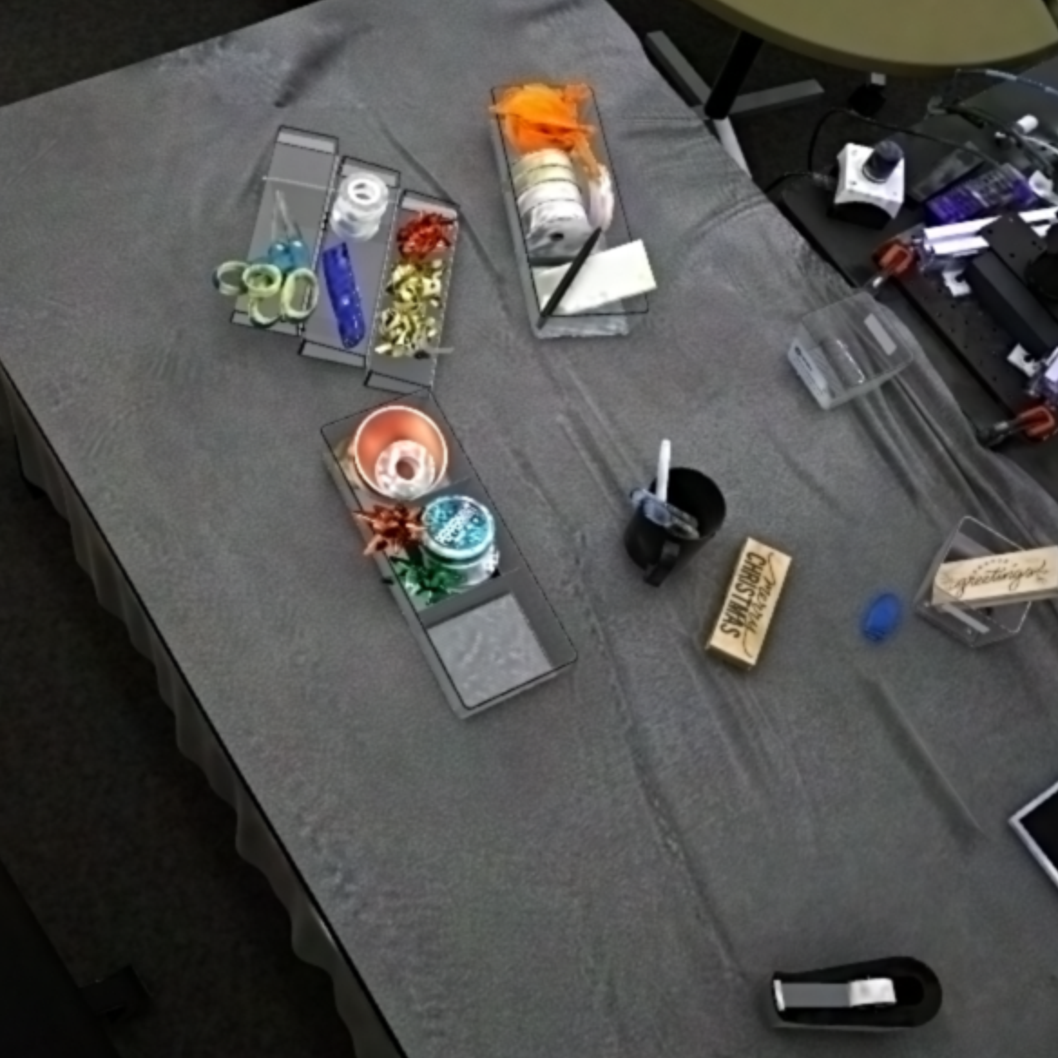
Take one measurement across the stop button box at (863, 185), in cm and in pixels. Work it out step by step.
Physical size ≈ 10.4 cm
Edges: (817, 185), (903, 185)
Size in the image = 903 - 817 = 86 px
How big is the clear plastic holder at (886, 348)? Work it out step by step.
Physical size ≈ 11.8 cm
Edges: (801, 378), (887, 318)
Size in the image = sqrt((887 - 801)^2 + (378 - 318)^2) = 105 px
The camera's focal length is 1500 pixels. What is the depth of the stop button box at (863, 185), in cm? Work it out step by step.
Distance = focal length * physical size / size in the image = 1500 * 10.4 / 86 = 181.4 cm
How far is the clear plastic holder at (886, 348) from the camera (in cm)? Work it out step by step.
Distance = focal length * physical size / size in the image = 1500 * 11.8 / 105 = 168.6 cm
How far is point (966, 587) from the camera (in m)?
1.59
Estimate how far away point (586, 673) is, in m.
1.53
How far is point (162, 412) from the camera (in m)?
1.59
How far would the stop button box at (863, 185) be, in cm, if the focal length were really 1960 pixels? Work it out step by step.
Distance = focal length * physical size / size in the image = 1960 * 10.4 / 86 = 237.0 cm
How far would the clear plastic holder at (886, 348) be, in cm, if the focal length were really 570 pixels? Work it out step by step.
Distance = focal length * physical size / size in the image = 570 * 11.8 / 105 = 64.1 cm
